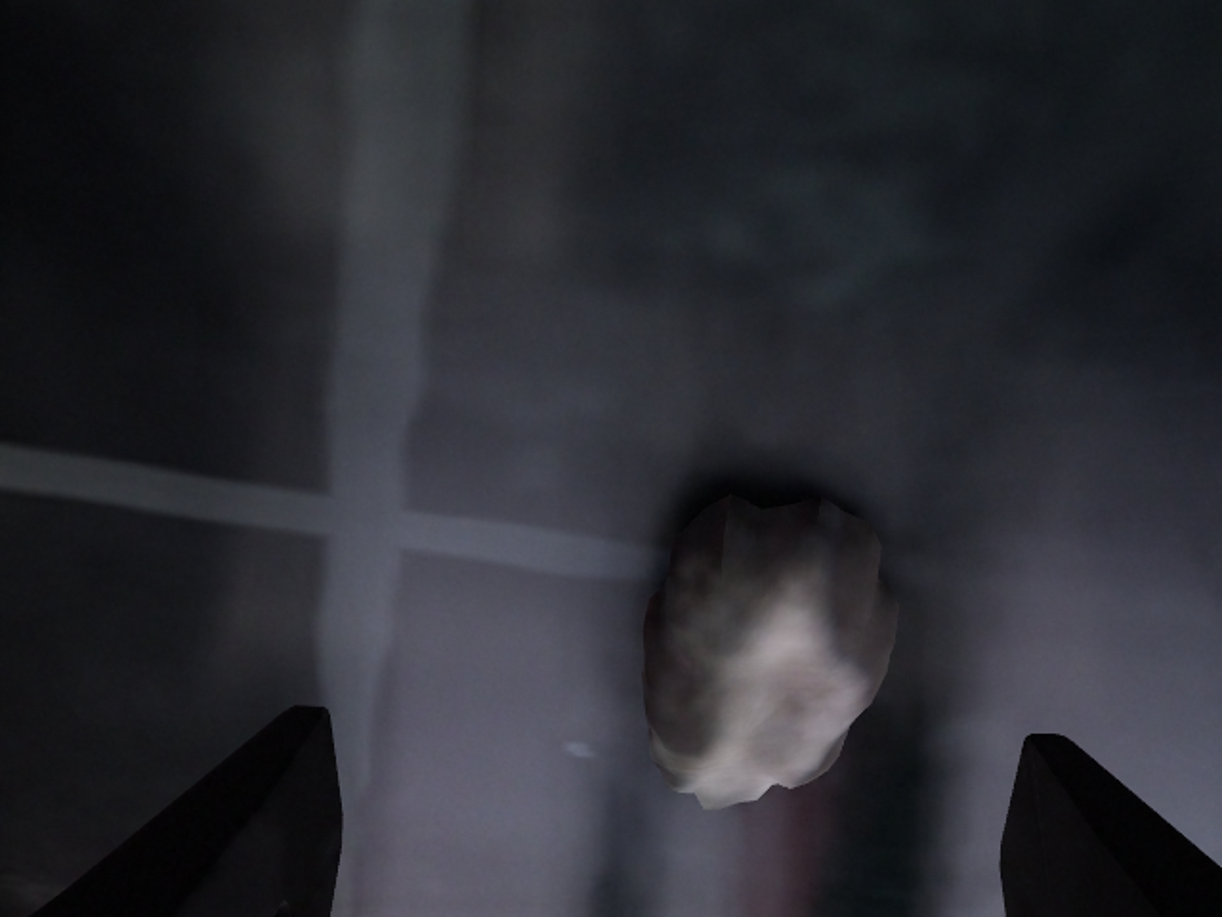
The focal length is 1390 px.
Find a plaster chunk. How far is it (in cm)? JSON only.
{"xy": [743, 589], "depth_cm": 13.2}
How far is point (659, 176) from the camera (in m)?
0.103
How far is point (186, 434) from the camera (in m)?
0.132
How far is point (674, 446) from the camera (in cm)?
12.9
